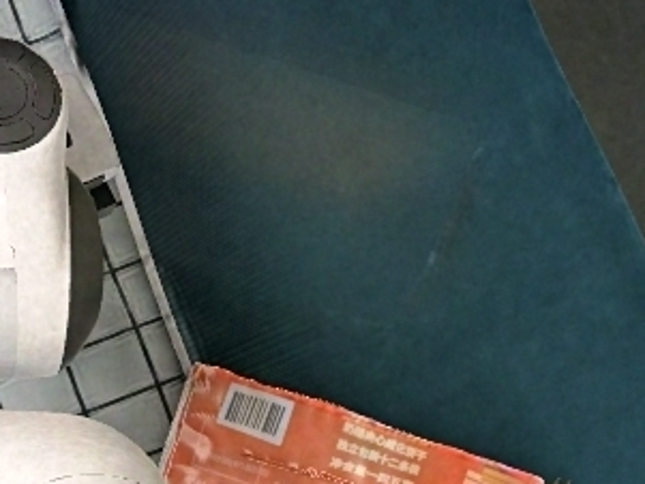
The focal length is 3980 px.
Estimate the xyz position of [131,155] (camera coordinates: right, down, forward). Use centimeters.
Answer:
(-11.8, -5.4, 245.0)

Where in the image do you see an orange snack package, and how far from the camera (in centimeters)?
(279, 446), 236.2 centimeters

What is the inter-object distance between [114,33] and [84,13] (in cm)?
2.2

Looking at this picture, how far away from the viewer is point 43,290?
6.874 ft

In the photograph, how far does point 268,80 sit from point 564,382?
26.1cm

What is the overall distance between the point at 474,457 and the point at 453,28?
28.0cm

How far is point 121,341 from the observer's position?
7.953ft

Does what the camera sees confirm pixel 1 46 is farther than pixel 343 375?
No

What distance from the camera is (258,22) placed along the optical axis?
8.092ft

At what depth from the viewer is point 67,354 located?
2.117m

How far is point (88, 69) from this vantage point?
8.069ft

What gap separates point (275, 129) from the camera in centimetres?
245.4

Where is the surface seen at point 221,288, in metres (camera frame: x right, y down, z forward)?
(-0.062, 0.028, 2.436)

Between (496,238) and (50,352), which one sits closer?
(50,352)

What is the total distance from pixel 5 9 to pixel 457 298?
33.2cm

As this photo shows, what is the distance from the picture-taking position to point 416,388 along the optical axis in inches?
95.52

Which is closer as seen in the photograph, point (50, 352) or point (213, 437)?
point (50, 352)

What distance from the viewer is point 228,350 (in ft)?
7.968
